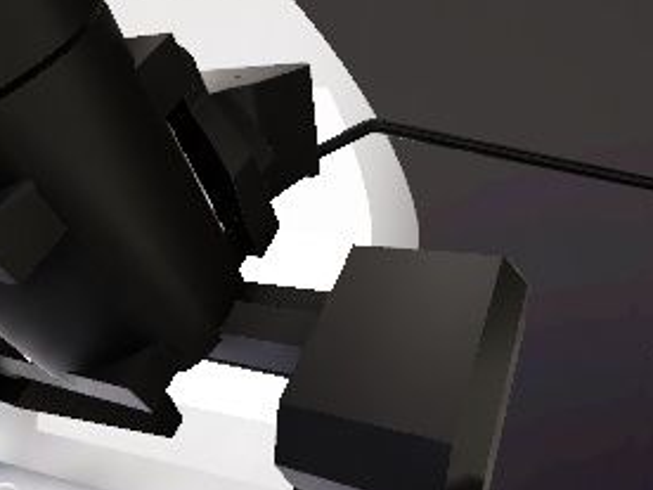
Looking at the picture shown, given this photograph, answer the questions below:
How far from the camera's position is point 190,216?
10.8 cm

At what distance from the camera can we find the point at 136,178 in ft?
0.307

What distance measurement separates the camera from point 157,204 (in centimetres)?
9.8

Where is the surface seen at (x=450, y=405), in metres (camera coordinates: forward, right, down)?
(0.082, 0.021, 0.029)

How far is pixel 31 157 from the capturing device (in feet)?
0.260

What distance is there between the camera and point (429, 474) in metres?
0.078

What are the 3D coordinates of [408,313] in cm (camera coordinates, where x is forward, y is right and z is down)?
(10.0, 1.6, 1.6)

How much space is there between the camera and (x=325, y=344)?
0.324 ft

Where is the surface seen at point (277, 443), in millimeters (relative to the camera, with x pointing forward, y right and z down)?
(90, -9, 40)

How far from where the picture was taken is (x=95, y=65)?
0.284ft

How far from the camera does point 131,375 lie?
9.9 cm

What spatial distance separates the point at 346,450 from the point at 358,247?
4.9 cm

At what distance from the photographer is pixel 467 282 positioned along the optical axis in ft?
0.336

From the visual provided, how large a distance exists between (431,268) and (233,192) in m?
0.049
